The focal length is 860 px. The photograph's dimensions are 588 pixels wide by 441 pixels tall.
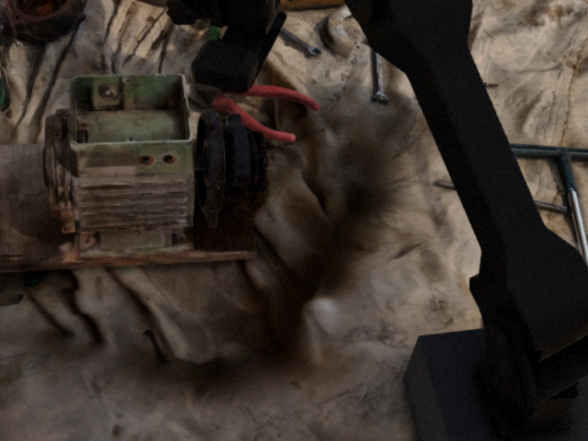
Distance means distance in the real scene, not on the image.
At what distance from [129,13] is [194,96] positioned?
0.608 ft

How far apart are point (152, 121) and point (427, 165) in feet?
1.070

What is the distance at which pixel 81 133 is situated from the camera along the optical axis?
2.650 feet

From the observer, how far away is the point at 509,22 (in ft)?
3.780

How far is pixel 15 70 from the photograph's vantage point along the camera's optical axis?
41.33 inches

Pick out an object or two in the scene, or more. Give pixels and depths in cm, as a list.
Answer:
- off-white curved crescent (332, 26): 108.6 cm
- dark rotor (228, 161): 84.3 cm
- silver open-end wrench (385, 100): 104.0 cm
- green motor housing (131, 150): 76.7 cm
- red-handled pliers (253, 124): 98.1 cm

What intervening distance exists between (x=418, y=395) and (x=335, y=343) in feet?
0.344

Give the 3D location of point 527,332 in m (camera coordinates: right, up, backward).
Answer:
(0.164, -0.078, -0.600)

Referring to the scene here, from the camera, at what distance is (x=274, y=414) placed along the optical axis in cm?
78.1

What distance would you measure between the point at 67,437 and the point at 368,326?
0.295 metres

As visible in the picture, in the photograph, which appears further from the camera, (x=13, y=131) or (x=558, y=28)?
(x=558, y=28)

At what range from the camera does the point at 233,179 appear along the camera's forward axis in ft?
2.760

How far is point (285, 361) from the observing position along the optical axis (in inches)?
31.97

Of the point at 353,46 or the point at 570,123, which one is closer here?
the point at 570,123

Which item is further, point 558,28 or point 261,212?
point 558,28

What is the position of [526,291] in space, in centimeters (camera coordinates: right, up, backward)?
(16.4, -5.0, -60.3)

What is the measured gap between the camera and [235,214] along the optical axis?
914 millimetres

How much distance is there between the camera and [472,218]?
0.638 meters
